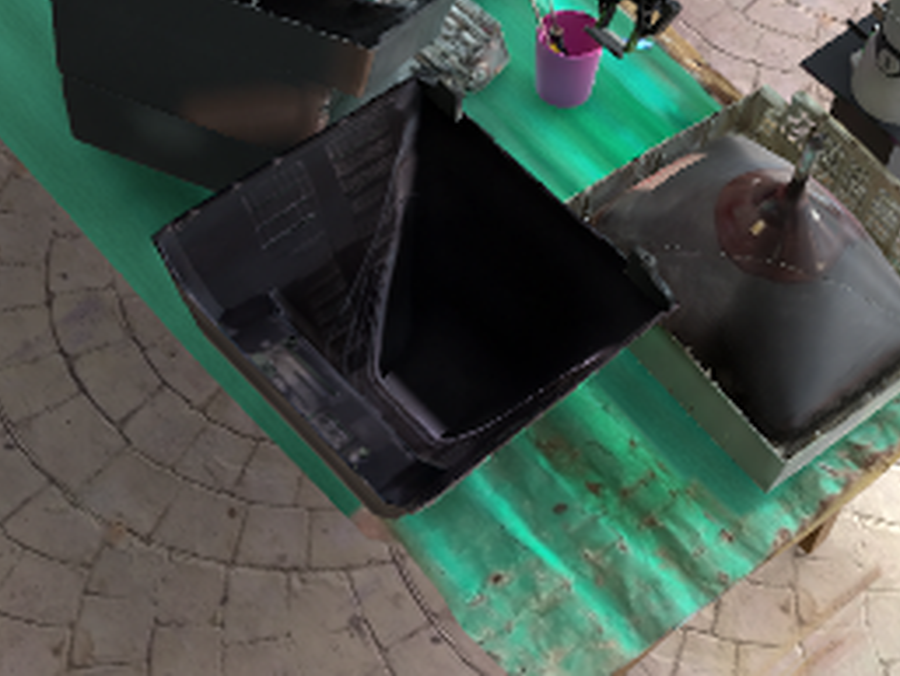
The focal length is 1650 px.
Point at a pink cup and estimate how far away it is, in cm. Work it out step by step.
Pixel: (572, 71)
Endpoints: (569, 10), (569, 107)
Size in pixels = 107 - 10 = 97 px
Actual size ~ 15.3 cm
Distance = focal length * actual size / size in pixels = 1650 * 15.3 / 97 = 260.3 cm
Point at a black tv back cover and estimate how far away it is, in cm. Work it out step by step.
Pixel: (450, 323)
Endpoints: (303, 140), (532, 424)
Size in pixels = sqrt((532 - 303)**2 + (424 - 140)**2) = 365 px
Actual size ~ 46.8 cm
Distance = focal length * actual size / size in pixels = 1650 * 46.8 / 365 = 211.6 cm
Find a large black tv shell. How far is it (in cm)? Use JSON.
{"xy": [215, 89], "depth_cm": 220.0}
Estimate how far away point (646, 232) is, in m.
2.29
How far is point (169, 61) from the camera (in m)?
2.20
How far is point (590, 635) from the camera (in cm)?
208.8
